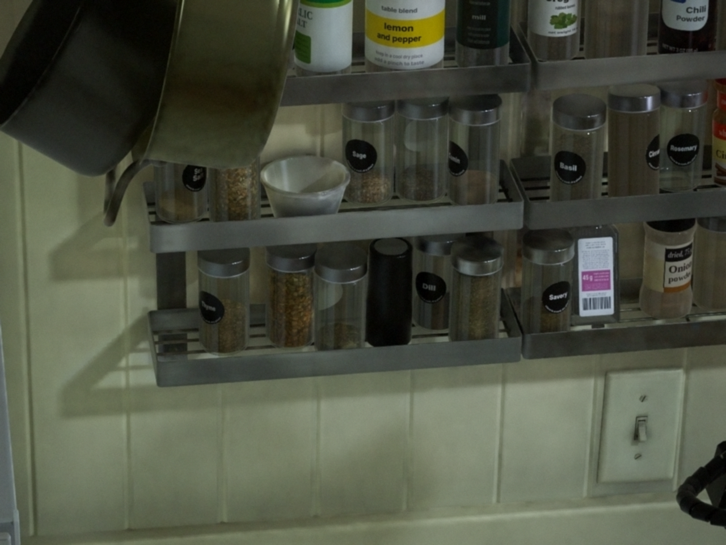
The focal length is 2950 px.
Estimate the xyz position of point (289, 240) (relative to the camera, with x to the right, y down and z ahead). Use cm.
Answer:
(-6.0, -2.6, 241.9)

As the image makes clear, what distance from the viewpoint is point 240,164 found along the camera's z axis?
210.2cm

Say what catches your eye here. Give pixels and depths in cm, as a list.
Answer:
- basil jar [587,156]: 242.7 cm
- spice jar [672,278]: 253.7 cm

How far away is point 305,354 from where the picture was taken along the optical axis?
247.1 cm

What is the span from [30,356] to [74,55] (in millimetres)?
520

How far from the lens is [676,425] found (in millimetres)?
2667

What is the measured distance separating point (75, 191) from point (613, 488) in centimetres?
58.6

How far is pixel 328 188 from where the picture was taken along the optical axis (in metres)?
2.465

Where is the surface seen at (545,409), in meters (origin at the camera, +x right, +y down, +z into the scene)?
(0.163, 0.123, 2.639)

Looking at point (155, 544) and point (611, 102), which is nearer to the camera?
point (611, 102)

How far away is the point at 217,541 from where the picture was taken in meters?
2.625

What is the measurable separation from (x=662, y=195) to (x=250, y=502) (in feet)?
1.566

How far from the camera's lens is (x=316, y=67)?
7.767 feet

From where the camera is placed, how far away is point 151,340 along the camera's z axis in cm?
249.8

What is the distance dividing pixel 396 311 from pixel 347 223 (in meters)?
0.109

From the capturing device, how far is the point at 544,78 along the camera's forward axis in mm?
2386

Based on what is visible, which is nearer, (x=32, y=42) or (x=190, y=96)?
(x=190, y=96)

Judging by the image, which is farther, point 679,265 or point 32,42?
point 679,265
